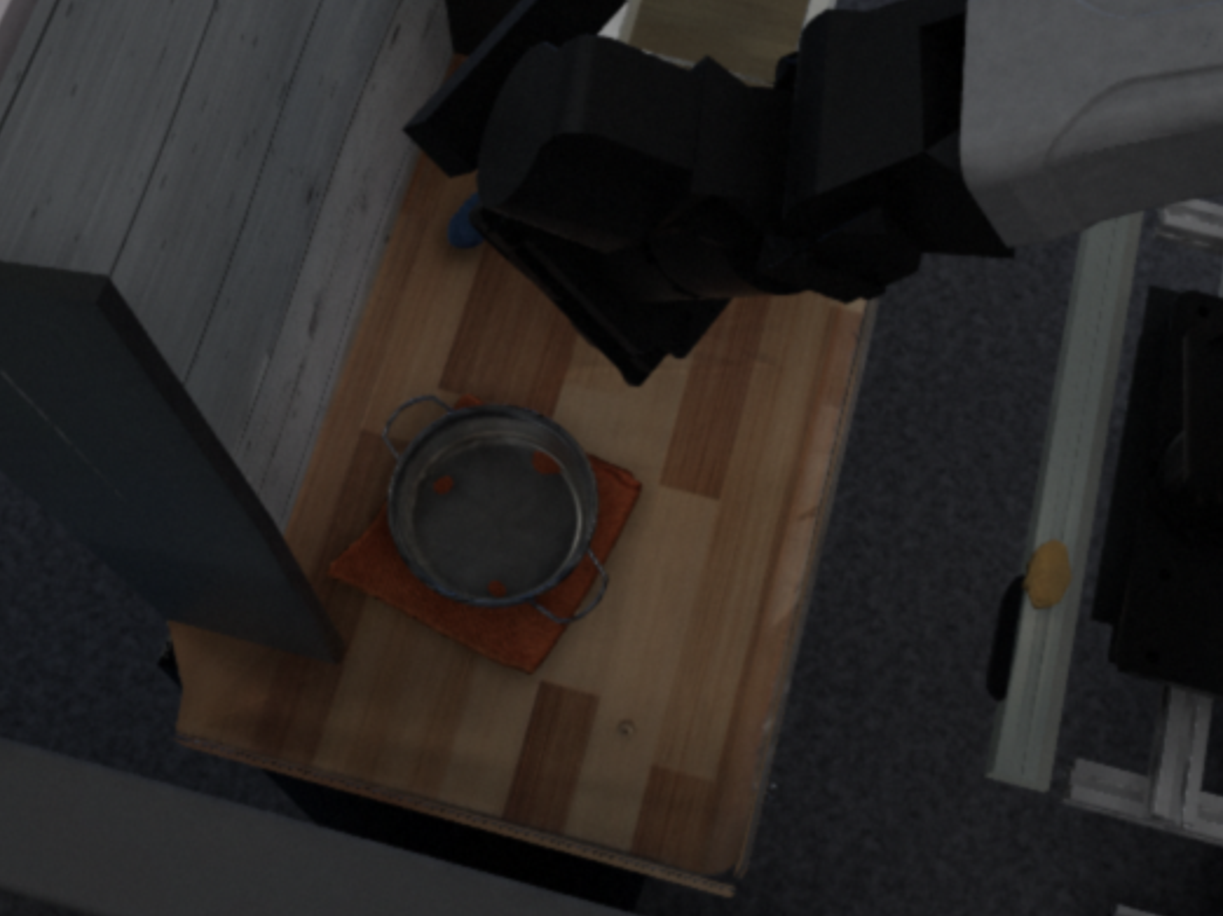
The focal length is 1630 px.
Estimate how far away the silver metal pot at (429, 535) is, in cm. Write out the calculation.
Real size ≈ 9.8 cm
Edge pixels: (387, 498), (597, 521)
Size in pixels = √((597 - 387)² + (521 - 498)²) = 211 px
Distance from the camera = focal length × real size / size in pixels = 1630 × 9.8 / 211 = 75.7 cm
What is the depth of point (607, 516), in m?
0.787
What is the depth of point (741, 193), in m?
0.515
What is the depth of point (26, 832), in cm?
51.1
